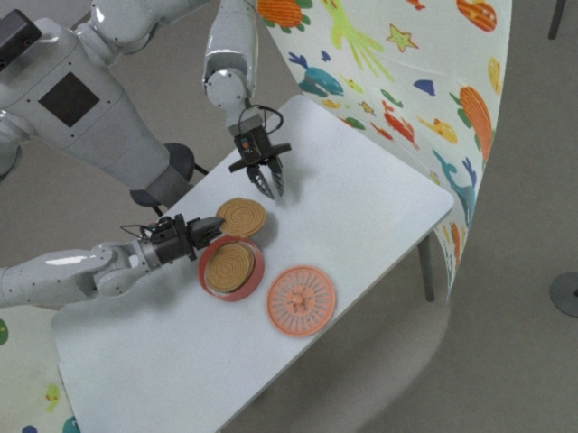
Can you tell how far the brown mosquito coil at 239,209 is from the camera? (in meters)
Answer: 0.93 metres
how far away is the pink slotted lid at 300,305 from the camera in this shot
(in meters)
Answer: 0.87 metres
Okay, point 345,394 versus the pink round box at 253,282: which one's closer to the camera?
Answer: the pink round box at 253,282
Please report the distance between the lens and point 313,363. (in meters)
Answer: 1.54 metres
